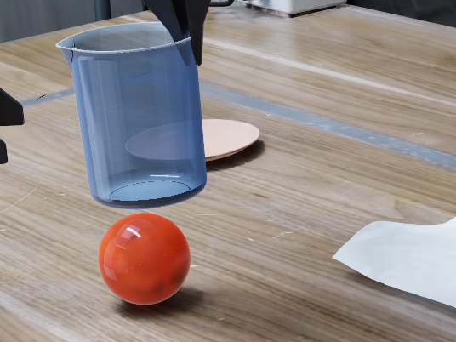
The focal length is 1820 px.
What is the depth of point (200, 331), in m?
1.043
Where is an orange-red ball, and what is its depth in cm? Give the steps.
Position in the image: (132, 265)
Edges: (98, 258), (190, 258)
Size in the image = 190 - 98 = 92 px
Real size ≈ 5.4 cm
Depth = focal length · real size / size in the image = 1820 · 5.4 / 92 = 106.8 cm
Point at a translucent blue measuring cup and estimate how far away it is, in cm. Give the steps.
Position in the image: (159, 133)
Edges: (80, 128), (200, 101)
Size in the image = √((200 - 80)² + (128 - 101)²) = 123 px
Real size ≈ 7.0 cm
Depth = focal length · real size / size in the image = 1820 · 7.0 / 123 = 103.6 cm
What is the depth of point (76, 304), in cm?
109.3
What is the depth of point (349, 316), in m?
1.049
